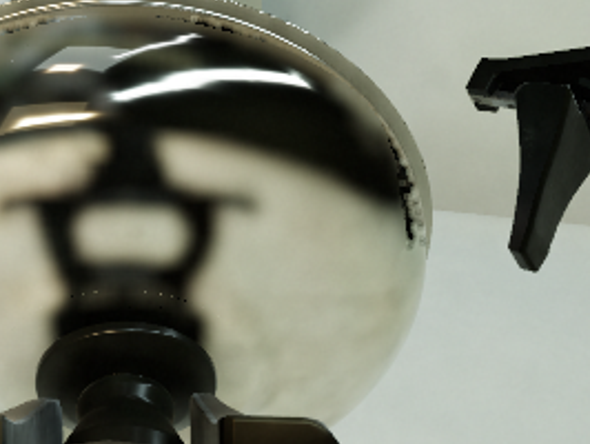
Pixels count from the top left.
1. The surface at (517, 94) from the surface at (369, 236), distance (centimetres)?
14.1 cm
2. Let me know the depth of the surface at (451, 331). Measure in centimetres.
96.1 cm
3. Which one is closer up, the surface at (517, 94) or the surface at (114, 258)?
The surface at (114, 258)
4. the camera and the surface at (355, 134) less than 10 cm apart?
No
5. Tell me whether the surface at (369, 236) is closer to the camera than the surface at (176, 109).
No
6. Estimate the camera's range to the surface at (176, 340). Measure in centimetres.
18.2 cm
